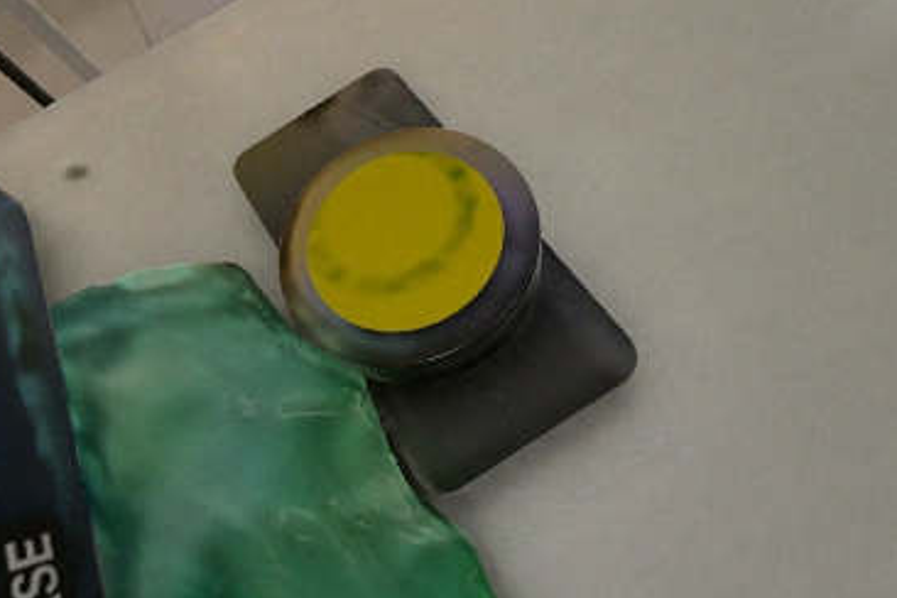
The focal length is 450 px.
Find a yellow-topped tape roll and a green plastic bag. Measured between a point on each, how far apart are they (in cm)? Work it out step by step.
Yellow-topped tape roll: pixel (430, 295), depth ≈ 10.5 cm
Green plastic bag: pixel (253, 577), depth ≈ 9.6 cm
Gap in the image plane ≈ 7.1 cm
Depth gap = 10.5 − 9.6 = 0.9 cm
Total distance = √(gap in the image plane² + depth gap²) = √(7.1² + 0.9²) = 7.2 cm
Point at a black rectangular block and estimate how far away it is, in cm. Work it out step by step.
Location: (530, 398)
Opposite edges: (399, 453), (597, 301)
Span in the image = √((597 − 399)² + (453 − 301)²) = 250 px
Actual span ≈ 6.4 cm
Distance from the camera = focal length × actual span / span in the image = 450 × 6.4 / 250 = 11.5 cm
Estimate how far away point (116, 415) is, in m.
0.108
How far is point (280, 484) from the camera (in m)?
0.103
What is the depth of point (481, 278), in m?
0.104
